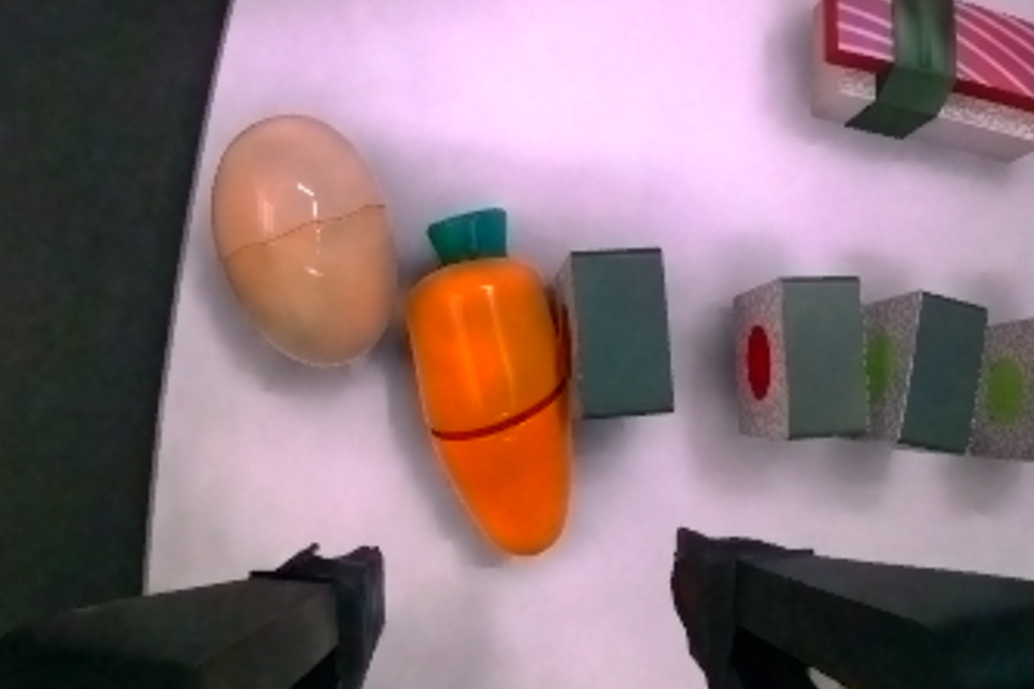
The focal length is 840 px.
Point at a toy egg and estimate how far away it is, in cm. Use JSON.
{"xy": [287, 178], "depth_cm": 17.7}
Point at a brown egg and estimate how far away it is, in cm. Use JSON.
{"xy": [299, 305], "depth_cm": 18.0}
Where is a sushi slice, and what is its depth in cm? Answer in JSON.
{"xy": [811, 336], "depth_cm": 17.7}
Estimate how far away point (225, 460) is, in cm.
21.0
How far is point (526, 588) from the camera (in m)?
0.20
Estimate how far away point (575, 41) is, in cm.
22.6
